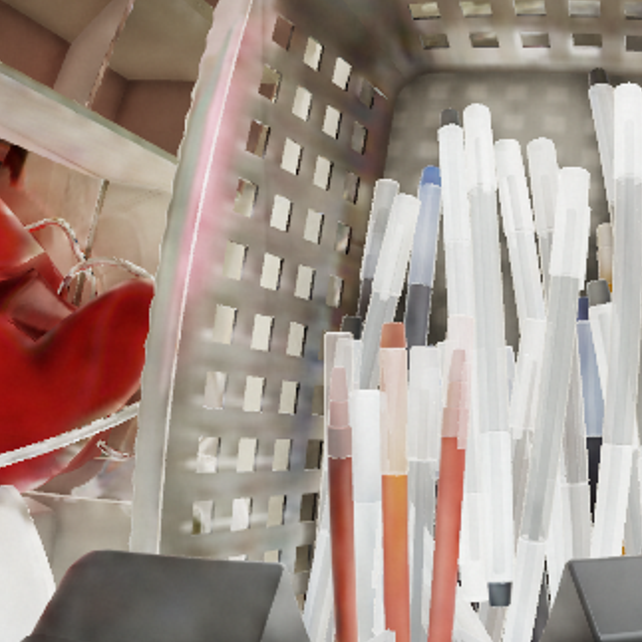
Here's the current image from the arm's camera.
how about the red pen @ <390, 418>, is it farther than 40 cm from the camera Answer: no
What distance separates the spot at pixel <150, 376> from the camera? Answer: 15.2 cm
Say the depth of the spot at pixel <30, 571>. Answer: 15.7 cm
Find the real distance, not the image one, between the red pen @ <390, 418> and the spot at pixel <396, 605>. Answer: 5.0 cm
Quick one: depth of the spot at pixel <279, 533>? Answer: 18.1 cm
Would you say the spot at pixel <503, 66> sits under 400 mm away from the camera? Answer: yes
